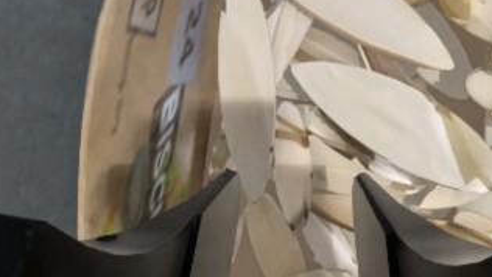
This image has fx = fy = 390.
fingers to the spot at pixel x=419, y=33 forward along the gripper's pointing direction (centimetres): 6
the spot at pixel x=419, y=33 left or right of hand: right
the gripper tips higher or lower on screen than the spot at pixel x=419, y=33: lower
